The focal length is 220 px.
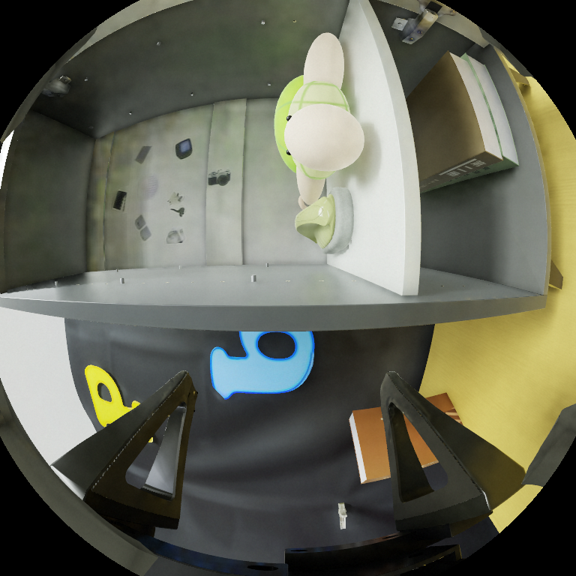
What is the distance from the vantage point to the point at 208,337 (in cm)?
57.2

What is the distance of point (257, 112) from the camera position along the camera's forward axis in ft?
1.20

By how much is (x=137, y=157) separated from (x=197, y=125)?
0.529 feet

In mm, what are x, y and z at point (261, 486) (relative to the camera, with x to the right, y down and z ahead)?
(-95, 707, 571)

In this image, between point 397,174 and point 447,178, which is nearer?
point 397,174

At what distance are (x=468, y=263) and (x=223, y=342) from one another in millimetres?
575

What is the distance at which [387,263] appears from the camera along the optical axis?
164 mm

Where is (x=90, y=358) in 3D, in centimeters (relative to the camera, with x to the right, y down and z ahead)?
(-75.0, 26.9, 58.1)

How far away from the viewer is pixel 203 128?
369mm

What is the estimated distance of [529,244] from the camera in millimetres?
144

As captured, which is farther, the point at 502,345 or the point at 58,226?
the point at 58,226

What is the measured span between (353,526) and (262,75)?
4.365ft

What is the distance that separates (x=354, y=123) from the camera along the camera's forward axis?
0.468 feet

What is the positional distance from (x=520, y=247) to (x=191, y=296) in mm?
349

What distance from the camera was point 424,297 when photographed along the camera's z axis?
5.44 inches

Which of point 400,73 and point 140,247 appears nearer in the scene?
point 400,73

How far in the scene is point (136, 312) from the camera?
12.3 cm

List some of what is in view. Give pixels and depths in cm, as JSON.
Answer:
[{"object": "book", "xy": [503, 166], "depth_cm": 15.1}]
